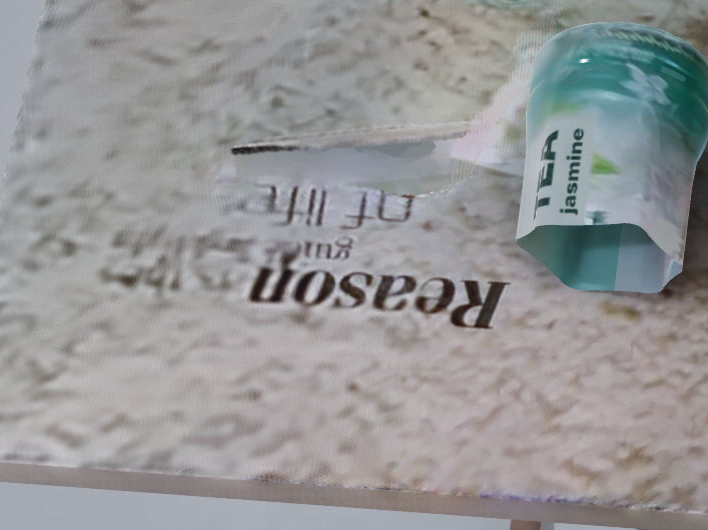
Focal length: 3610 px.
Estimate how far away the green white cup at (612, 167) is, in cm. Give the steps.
Physical span ≈ 9.6 cm
Edge pixels: (599, 289), (628, 23)
Apparent span = sqrt((628 - 599)^2 + (289 - 23)^2) = 268 px
Depth = focal length * physical span / apparent span = 3610 * 9.6 / 268 = 129.3 cm
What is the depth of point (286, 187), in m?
1.315
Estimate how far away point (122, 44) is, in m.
1.354
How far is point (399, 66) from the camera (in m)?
1.338
